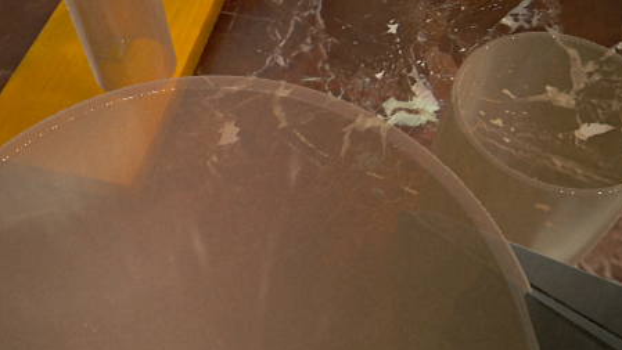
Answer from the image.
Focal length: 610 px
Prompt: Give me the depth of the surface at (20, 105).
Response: Approx. 397mm

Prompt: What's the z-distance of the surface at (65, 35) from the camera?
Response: Approx. 433mm

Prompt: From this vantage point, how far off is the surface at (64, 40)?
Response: Approx. 430mm

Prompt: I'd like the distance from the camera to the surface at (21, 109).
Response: Approx. 395mm

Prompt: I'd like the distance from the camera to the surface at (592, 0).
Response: Approx. 489mm

